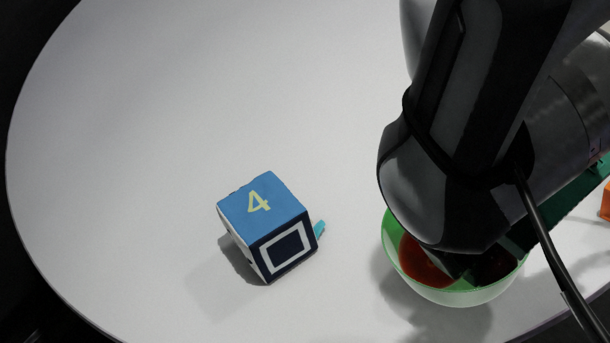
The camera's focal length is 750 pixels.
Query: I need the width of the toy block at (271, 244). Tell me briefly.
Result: About 8.4 cm across.
